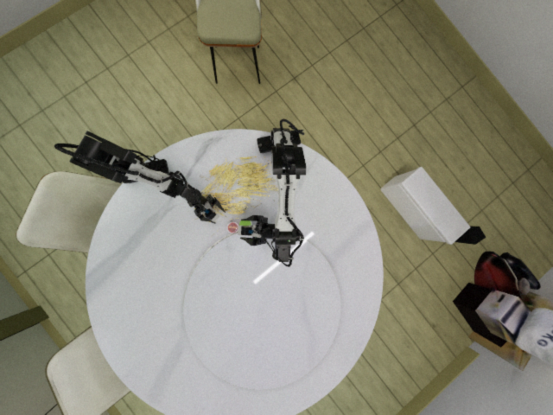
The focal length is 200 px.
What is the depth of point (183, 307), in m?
0.877
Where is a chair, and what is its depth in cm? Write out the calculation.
Location: (238, 31)
Edge pixels: (201, 41), (260, 41)
Size in the image = 260 - 201 = 59 px
True size ≈ 38.2 cm
Depth = focal length × true size / size in the image = 200 × 38.2 / 59 = 129.5 cm
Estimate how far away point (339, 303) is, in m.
0.919
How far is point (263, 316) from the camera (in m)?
0.895
